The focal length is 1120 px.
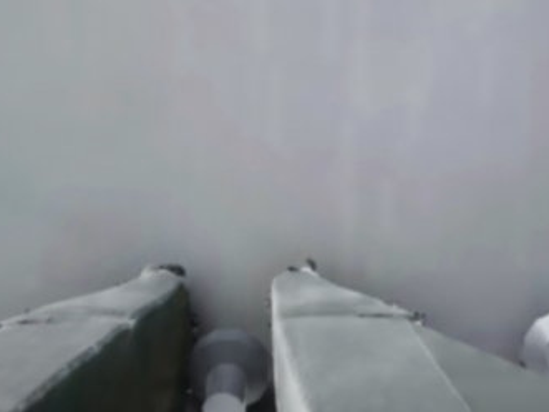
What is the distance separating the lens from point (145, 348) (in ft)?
0.31

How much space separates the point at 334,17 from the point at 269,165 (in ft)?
0.06

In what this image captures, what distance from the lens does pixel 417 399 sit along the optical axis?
0.207 feet

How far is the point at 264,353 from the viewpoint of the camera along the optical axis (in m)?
0.11

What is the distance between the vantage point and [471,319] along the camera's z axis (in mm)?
117

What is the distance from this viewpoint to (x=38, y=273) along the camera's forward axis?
119 millimetres

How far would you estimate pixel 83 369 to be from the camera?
0.255 ft

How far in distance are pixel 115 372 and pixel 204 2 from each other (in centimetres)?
4.7

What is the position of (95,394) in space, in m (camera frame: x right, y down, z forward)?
(-0.013, 0.013, 0.081)

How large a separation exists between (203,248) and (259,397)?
17 millimetres

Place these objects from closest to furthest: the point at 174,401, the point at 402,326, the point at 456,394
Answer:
the point at 456,394
the point at 402,326
the point at 174,401

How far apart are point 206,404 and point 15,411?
4.2 centimetres

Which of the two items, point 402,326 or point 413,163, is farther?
point 413,163

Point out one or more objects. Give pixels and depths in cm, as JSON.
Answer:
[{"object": "grey peg", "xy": [216, 371], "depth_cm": 11.0}]

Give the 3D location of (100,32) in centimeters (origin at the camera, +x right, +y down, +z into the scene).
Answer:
(-1.8, -1.8, 11.8)

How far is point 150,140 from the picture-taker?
4.66 inches

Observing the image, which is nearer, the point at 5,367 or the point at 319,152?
the point at 5,367

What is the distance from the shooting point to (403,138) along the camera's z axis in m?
0.12
